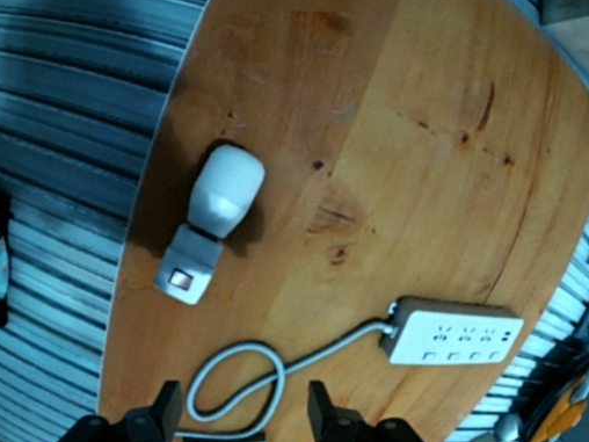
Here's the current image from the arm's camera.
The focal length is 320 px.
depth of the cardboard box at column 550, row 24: 26.3 cm
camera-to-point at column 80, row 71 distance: 23.2 cm
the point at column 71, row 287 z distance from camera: 28.7 cm
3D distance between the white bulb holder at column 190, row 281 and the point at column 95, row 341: 20.4 cm
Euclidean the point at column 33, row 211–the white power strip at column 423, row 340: 45.7 cm
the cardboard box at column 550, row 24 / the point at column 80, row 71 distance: 54.3 cm
